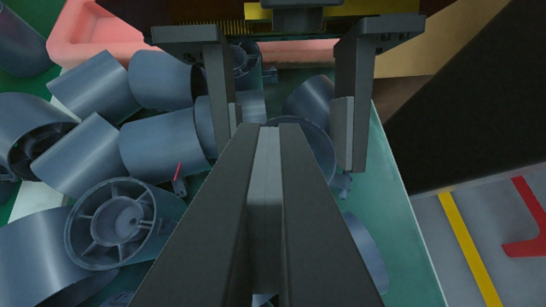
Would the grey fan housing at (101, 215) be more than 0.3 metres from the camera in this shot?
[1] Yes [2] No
2

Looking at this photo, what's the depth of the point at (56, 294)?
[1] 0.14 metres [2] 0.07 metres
1

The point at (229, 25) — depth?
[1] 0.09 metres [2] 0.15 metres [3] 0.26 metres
1

